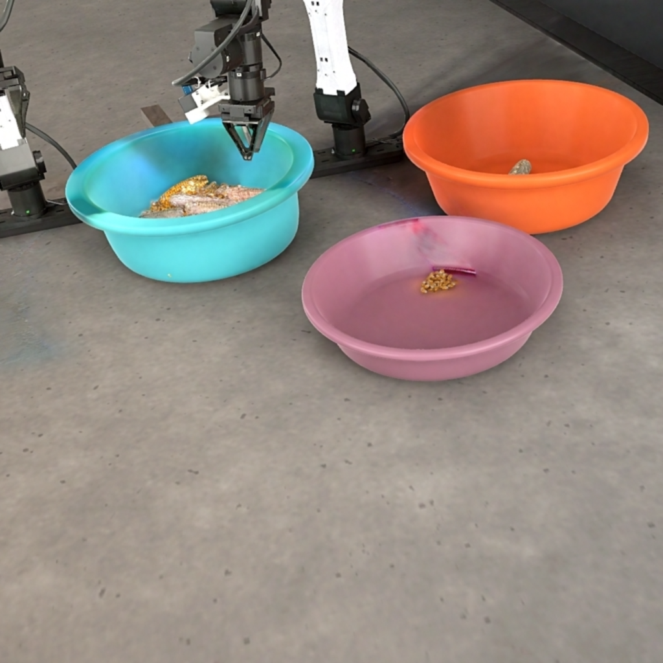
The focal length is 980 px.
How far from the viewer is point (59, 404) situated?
1.391 meters

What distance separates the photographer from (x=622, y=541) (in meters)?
1.073

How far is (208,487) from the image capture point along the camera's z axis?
121.8 centimetres

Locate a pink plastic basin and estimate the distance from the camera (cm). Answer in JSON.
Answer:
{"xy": [377, 267], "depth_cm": 154.8}

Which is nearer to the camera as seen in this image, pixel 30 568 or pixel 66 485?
pixel 30 568

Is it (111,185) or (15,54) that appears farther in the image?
(15,54)

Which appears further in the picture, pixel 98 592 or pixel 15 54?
pixel 15 54

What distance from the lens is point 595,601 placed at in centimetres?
101.2

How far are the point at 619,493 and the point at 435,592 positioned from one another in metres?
0.256

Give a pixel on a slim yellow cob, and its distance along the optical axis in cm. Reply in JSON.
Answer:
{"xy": [164, 204], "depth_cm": 179.3}

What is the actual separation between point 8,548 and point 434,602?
1.688 ft

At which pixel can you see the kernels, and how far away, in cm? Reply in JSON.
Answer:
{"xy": [429, 281], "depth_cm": 152.5}

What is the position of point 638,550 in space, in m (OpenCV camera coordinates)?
(0.333, 0.237, 1.061)

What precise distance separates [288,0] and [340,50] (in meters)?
1.225

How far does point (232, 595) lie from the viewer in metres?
1.073

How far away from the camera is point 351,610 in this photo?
1.038 m

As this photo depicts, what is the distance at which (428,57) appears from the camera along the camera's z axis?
2.357m

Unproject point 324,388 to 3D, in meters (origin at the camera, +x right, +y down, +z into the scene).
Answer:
(-0.009, 0.079, 1.353)

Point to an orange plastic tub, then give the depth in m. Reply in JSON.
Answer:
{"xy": [589, 135], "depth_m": 1.776}

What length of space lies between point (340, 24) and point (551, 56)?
0.740 metres

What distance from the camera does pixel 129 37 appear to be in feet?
9.051
